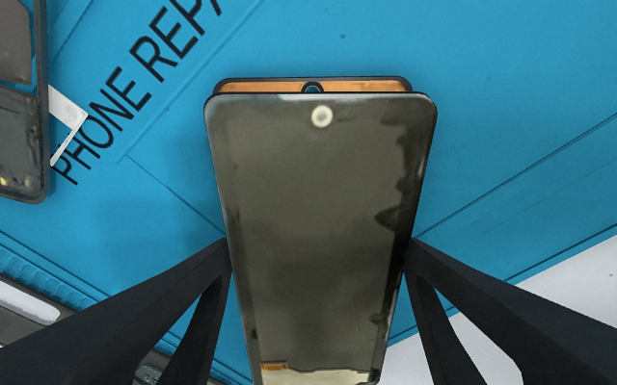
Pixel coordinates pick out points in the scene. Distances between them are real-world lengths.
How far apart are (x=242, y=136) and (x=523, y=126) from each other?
10.8 centimetres

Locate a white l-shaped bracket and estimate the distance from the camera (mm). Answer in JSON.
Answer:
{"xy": [73, 120], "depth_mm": 109}

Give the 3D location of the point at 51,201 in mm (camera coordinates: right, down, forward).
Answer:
(-115, 4, 128)

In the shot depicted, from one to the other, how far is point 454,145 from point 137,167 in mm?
132

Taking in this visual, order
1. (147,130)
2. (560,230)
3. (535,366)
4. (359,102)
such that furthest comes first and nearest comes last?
(560,230) > (147,130) > (359,102) > (535,366)

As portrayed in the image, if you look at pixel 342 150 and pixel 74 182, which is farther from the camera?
pixel 74 182

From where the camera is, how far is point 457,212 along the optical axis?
130 millimetres

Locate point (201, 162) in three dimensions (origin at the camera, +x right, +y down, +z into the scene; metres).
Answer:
(-0.045, -0.013, 0.120)

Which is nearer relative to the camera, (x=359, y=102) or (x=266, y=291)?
(x=359, y=102)

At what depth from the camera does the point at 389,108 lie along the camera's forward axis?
0.08 m

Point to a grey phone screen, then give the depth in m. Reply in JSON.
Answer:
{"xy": [343, 235], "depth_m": 0.106}

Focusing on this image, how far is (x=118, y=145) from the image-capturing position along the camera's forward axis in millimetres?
116

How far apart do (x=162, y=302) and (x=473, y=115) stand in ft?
0.40

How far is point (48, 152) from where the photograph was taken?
0.11 metres

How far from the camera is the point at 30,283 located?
15.1 centimetres

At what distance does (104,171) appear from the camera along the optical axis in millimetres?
121

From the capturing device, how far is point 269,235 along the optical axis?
0.344ft

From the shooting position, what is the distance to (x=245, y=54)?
10.0 cm

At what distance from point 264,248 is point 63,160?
9.3 cm
